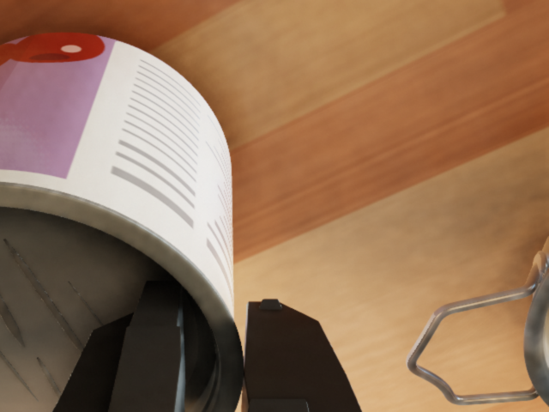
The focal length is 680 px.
Going 2 inches along the direction the fingers point: short of the silver metal pan at [533, 347] still? Return a boolean. -> False
Tell me whether the silver metal pan at [533, 347] is left or right of the end effector. -> right
